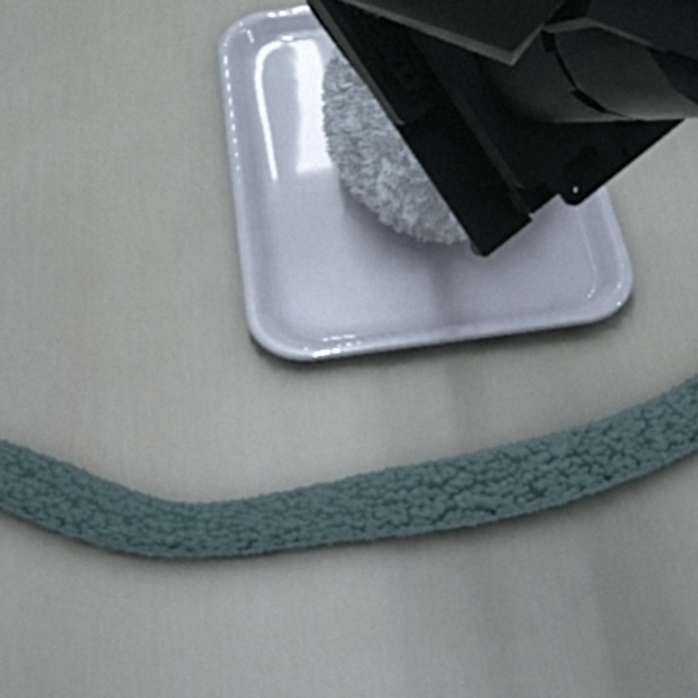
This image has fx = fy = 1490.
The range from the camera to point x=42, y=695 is 0.641 m.
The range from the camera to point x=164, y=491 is 0.701 m.
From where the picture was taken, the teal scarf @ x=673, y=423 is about 0.685 m away.
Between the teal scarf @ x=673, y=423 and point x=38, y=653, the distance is 0.304 m.
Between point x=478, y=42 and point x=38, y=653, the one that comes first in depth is point x=478, y=42.
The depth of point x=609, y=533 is 0.673 m.
